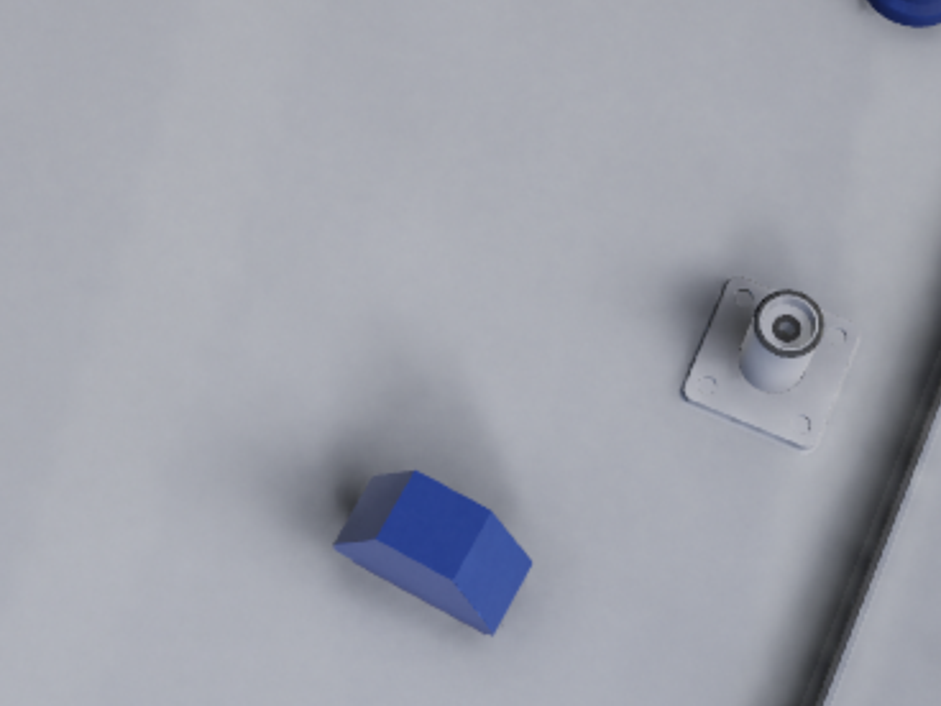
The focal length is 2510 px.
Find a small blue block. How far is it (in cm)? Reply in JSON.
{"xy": [446, 548], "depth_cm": 27.8}
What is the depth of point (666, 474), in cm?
30.7
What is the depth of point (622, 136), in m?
0.32
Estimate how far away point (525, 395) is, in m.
0.31
